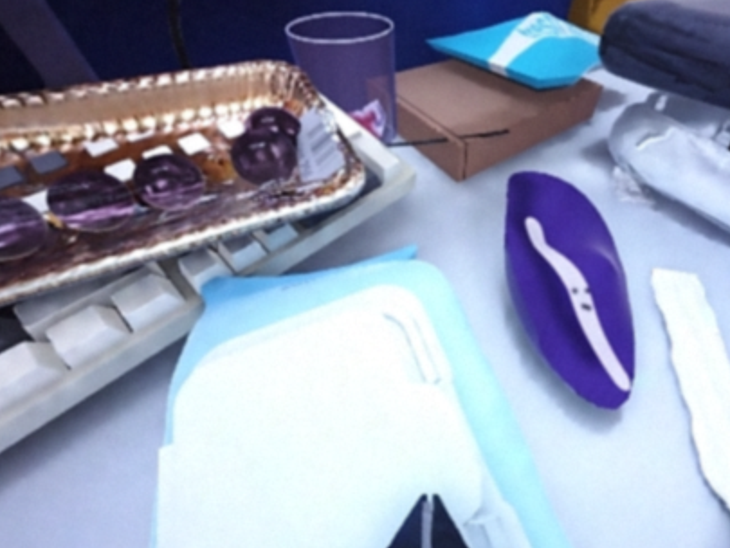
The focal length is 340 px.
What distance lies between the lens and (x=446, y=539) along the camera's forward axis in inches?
2.35

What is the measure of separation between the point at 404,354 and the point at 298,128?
0.489 feet

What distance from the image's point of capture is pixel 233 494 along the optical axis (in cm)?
9.4

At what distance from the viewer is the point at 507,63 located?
0.912 ft

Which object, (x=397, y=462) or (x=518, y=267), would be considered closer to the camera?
(x=397, y=462)

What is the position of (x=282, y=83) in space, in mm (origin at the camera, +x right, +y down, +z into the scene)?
(-46, -123, 236)

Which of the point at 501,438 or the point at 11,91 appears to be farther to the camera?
the point at 11,91

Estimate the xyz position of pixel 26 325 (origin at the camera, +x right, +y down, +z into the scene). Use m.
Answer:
(-0.131, 0.021, 0.172)

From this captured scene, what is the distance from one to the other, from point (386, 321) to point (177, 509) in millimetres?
69

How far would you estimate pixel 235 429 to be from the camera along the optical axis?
0.103 meters

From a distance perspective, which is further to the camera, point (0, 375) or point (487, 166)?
point (487, 166)

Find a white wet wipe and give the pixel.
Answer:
(714, 411)

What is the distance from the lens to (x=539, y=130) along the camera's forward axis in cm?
27.9

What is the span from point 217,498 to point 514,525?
0.074 m

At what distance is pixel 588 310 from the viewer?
0.143m

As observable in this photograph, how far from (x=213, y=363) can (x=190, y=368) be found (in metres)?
0.018

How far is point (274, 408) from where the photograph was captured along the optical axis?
103 mm

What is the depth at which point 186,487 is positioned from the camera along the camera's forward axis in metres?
0.098
